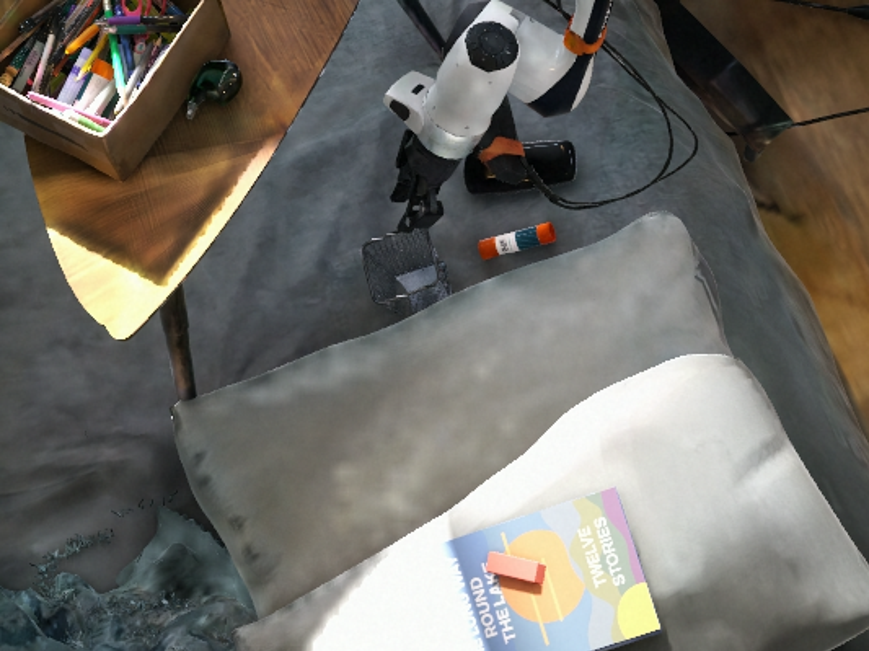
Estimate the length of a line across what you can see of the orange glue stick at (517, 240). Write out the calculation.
Actual size ≈ 8.2 cm
Opposite edges: (495, 246), (554, 231)
Size in the image = √((554 − 495)² + (246 − 231)²) = 61 px
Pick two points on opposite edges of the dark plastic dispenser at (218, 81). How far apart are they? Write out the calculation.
Actual size ≈ 6.8 cm
Opposite edges: (187, 94), (241, 73)
Size in the image = √((241 − 187)² + (94 − 73)²) = 58 px
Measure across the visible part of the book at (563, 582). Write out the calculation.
Actual size ≈ 23.8 cm
Opposite edges: (445, 621), (638, 559)
Size in the image = √((638 − 445)² + (621 − 559)²) = 203 px
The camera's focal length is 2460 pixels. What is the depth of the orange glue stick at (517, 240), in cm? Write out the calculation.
Distance from the camera = focal length × actual size / size in the image = 2460 × 8.2 / 61 = 330.7 cm
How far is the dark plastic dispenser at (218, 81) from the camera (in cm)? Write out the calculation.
Distance from the camera = focal length × actual size / size in the image = 2460 × 6.8 / 58 = 288.4 cm
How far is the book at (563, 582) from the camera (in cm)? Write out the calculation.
Distance from the camera = focal length × actual size / size in the image = 2460 × 23.8 / 203 = 288.4 cm
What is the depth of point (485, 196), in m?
3.413
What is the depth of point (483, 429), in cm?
305.0
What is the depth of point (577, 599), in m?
2.864
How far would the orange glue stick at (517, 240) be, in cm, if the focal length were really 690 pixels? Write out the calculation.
Distance from the camera = focal length × actual size / size in the image = 690 × 8.2 / 61 = 92.8 cm
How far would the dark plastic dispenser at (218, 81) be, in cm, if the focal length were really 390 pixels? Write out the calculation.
Distance from the camera = focal length × actual size / size in the image = 390 × 6.8 / 58 = 45.7 cm
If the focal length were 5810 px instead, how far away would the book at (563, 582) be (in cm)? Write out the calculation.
Distance from the camera = focal length × actual size / size in the image = 5810 × 23.8 / 203 = 681.2 cm
